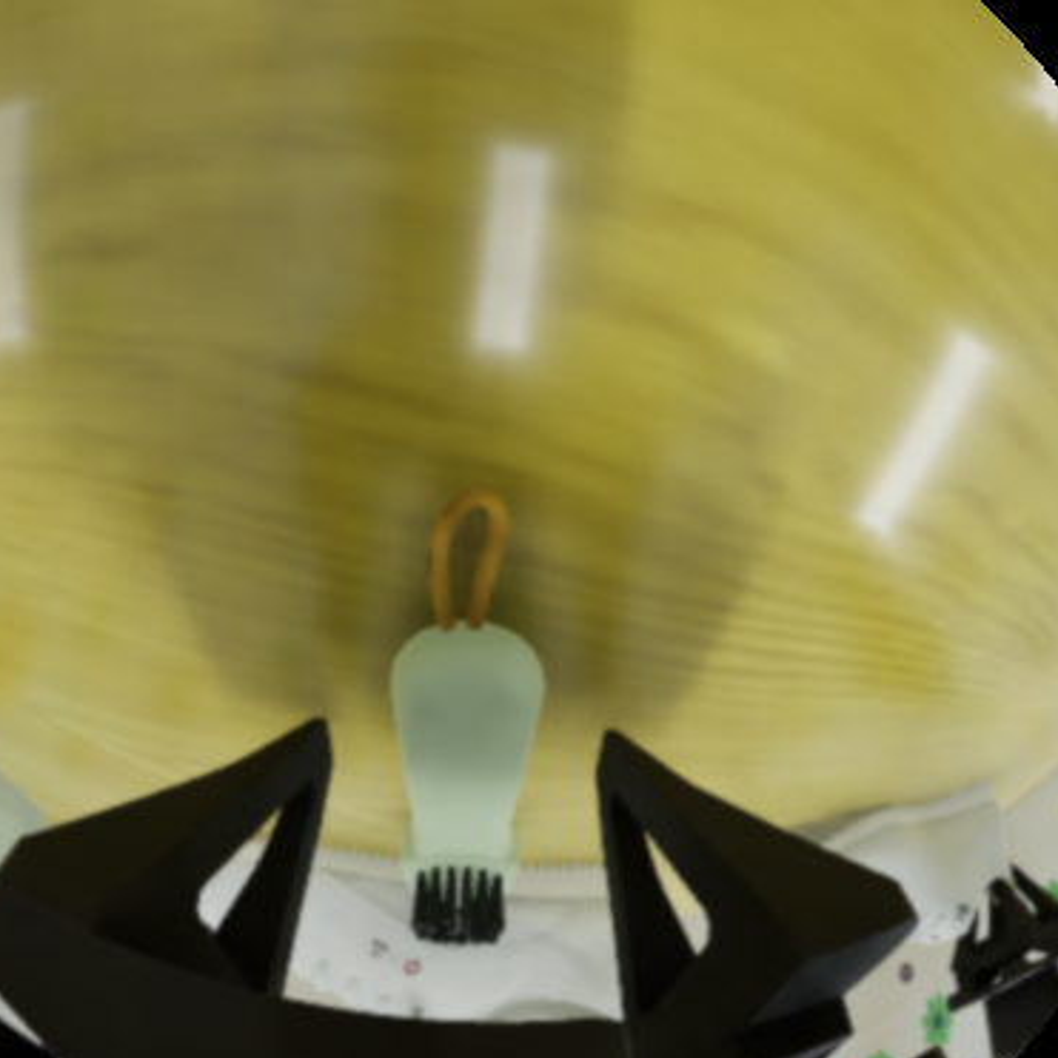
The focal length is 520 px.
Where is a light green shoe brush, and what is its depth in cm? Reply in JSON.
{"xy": [454, 677], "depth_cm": 8.1}
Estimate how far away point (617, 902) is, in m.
0.08
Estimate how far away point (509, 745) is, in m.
0.09
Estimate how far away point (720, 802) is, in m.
0.07
